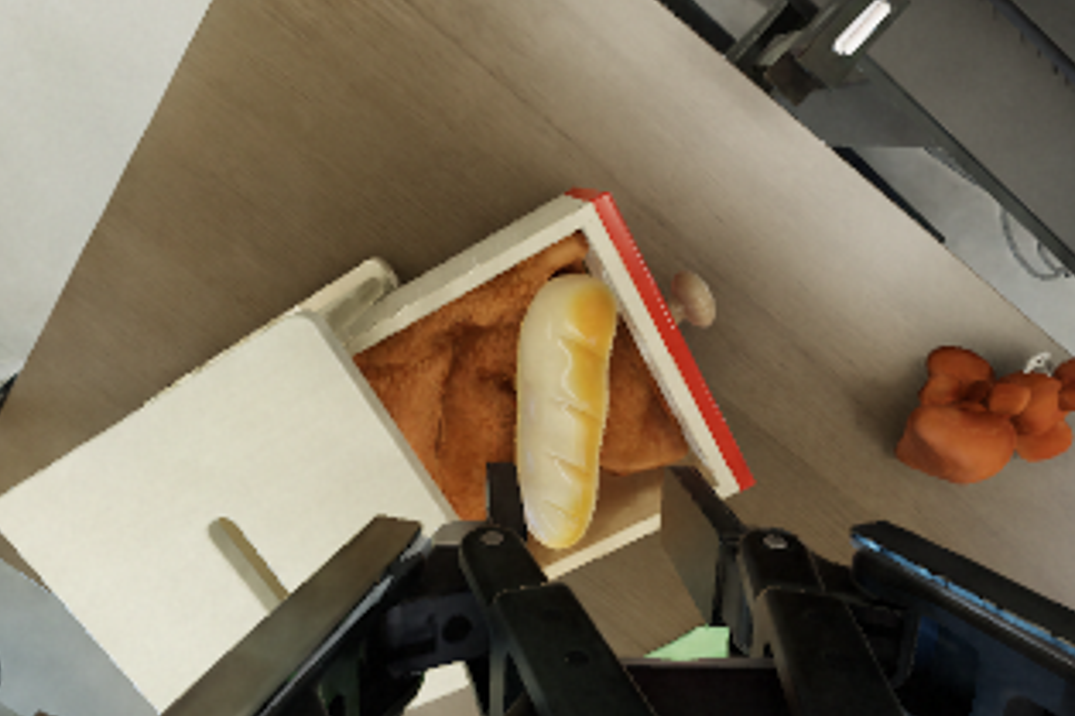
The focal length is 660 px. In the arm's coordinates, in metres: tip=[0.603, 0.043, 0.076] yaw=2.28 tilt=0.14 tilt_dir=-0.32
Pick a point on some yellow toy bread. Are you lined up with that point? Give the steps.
Yellow toy bread: pixel (563, 409)
Going straight down, the gripper lands at: (579, 410)
Error right in the image ≈ -0.006 m
Error up in the image ≈ 0.001 m
Image right, in the arm's axes = (cos(yaw), sin(yaw)) = (cos(2.28), sin(2.28)) = (-0.651, 0.759)
Image up, in the arm's axes = (-sin(yaw), cos(yaw)) = (-0.759, -0.651)
Move = error right × image right + error up × image up = -0.006 × (-0.651, 0.759) + 0.001 × (-0.759, -0.651) = (0.003, -0.005) m
Target = tip + move = (0.603, 0.043) + (0.003, -0.005) = (0.606, 0.038) m
Length of the move = √(0.003² + (-0.005)²) = 0.006 m
Lined up (within 0.02 m)? 0.006 < 0.02, so yes
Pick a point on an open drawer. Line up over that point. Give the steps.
Open drawer: pixel (717, 450)
Going straight down, the gripper lands at: (579, 410)
Error right in the image ≈ 0.048 m
Error up in the image ≈ -0.013 m
Image right, in the arm's axes = (cos(yaw), sin(yaw)) = (cos(2.28), sin(2.28)) = (-0.651, 0.759)
Image up, in the arm's axes = (-sin(yaw), cos(yaw)) = (-0.759, -0.651)
Move = error right × image right + error up × image up = 0.048 × (-0.651, 0.759) + (-0.013) × (-0.759, -0.651) = (-0.021, 0.045) m
Target = tip + move = (0.603, 0.043) + (-0.021, 0.045) = (0.582, 0.088) m
Length of the move = √((-0.021)² + 0.045²) = 0.050 m
Lined up before moving (within 0.02 m)? 0.050 ≥ 0.02, so no
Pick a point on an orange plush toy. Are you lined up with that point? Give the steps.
Orange plush toy: pixel (974, 409)
Going straight down, the gripper lands at: (579, 410)
Error right in the image ≈ 0.163 m
Error up in the image ≈ -0.016 m
Image right, in the arm's axes = (cos(yaw), sin(yaw)) = (cos(2.28), sin(2.28)) = (-0.651, 0.759)
Image up, in the arm's axes = (-sin(yaw), cos(yaw)) = (-0.759, -0.651)
Move = error right × image right + error up × image up = 0.163 × (-0.651, 0.759) + (-0.016) × (-0.759, -0.651) = (-0.094, 0.134) m
Target = tip + move = (0.603, 0.043) + (-0.094, 0.134) = (0.509, 0.177) m
Length of the move = √((-0.094)² + 0.134²) = 0.164 m
Lined up (within 0.02 m)? 0.164 ≥ 0.02, so no
